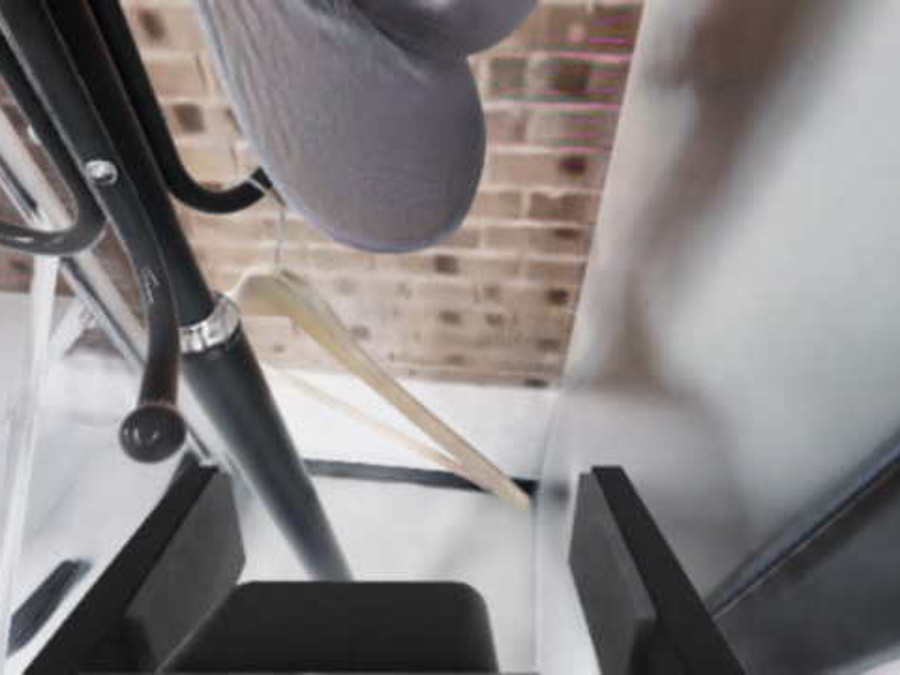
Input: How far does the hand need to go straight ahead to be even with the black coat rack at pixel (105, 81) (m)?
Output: 0.14 m
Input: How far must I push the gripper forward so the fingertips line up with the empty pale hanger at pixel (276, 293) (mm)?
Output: 271 mm
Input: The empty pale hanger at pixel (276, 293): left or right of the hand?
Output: Left
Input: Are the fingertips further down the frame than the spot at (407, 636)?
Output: No
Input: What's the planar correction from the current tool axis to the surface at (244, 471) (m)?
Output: 0.16 m left, then 0.18 m down
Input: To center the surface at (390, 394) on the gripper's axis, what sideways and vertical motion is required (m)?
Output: 0.03 m left, then 0.11 m down
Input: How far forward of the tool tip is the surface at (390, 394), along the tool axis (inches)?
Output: 10 in
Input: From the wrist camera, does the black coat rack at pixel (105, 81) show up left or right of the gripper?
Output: Left
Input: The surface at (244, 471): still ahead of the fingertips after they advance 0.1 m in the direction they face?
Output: Yes
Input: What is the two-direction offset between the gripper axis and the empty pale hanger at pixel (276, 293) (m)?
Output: 0.11 m left, then 0.03 m down
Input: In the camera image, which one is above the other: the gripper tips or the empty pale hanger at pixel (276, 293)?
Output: The empty pale hanger at pixel (276, 293)
